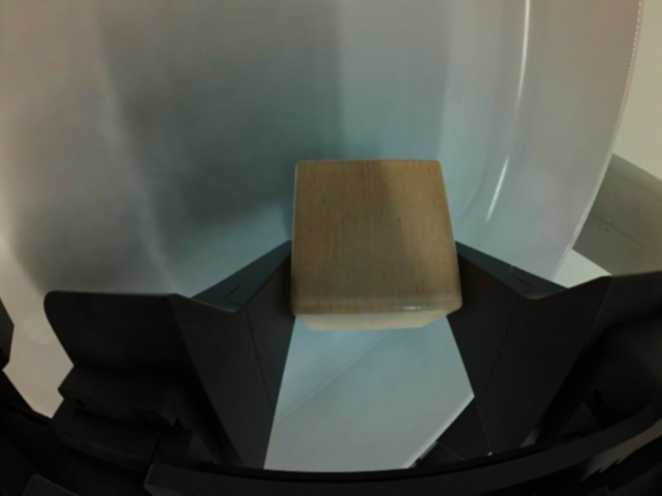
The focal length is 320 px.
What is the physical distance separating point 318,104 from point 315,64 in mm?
17

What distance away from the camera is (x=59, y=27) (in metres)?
0.049

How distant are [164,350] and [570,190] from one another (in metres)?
0.318

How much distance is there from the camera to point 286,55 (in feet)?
0.328

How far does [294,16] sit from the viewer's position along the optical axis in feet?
0.304

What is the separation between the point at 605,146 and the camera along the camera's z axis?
190mm

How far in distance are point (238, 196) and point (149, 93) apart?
0.170ft

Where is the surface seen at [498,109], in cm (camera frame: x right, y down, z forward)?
(13.9, -11.5, 22.6)

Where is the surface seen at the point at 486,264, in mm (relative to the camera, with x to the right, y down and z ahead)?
(40, 4, 76)

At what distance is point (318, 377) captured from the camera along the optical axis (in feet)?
0.706

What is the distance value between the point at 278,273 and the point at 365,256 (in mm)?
23

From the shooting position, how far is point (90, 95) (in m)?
0.065

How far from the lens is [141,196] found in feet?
0.302

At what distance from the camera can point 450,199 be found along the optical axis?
24.2 centimetres

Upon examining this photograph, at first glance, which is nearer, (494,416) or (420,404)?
(494,416)

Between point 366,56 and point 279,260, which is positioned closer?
point 279,260

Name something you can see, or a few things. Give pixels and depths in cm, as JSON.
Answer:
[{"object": "wooden cube", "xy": [386, 267], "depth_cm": 8.2}]

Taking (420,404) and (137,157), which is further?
(420,404)
